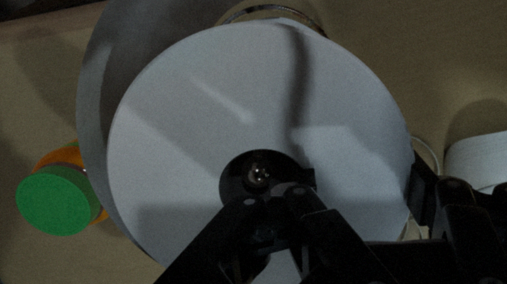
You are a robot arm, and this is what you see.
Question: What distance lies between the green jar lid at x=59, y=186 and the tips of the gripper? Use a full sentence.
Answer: The distance from the fingertips to the green jar lid at x=59, y=186 is 28.8 centimeters.

